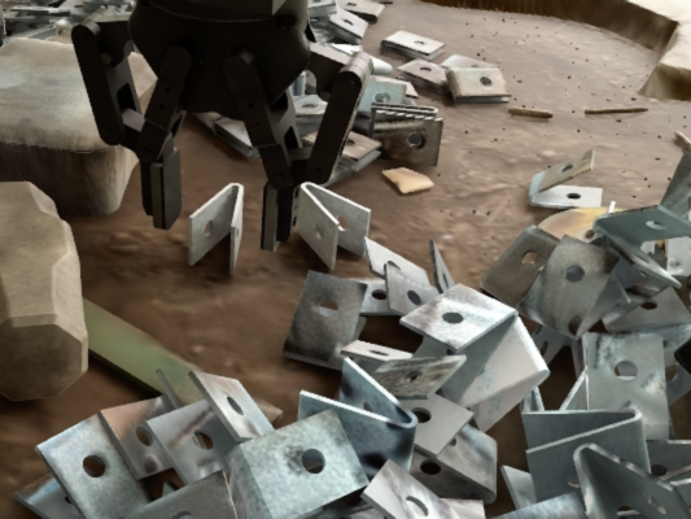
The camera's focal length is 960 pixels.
Query: How far is the grey metal bracket located at (217, 213) from where the picture was taken? (in m) A rough figure will do. Leave out the unit.
Result: 0.50
Query: So is the closed bracket located at (433, 51) further from the camera than 1 metre, would you say? (Y/N)
Result: N
Query: If I'm looking through this camera, how far away is the hammer located at (8, 295)? (in m) A rough figure will do. Leave out the unit.
Result: 0.38
Query: Estimate, in the real 3D scene, the distance from the hammer located at (8, 295) to the closed bracket located at (433, 51). (in m) A rough figure will do. Leave out the unit.
Result: 0.45
Query: How much extra distance from the camera does the spot at pixel (388, 70) have compared with the spot at pixel (138, 367)? (in m) A rough figure will do. Leave out the unit.
Result: 0.27
Query: Which is closer to where the photo was taken from, the spot at pixel (622, 354) or the spot at pixel (361, 157)?
Result: spot at pixel (622, 354)
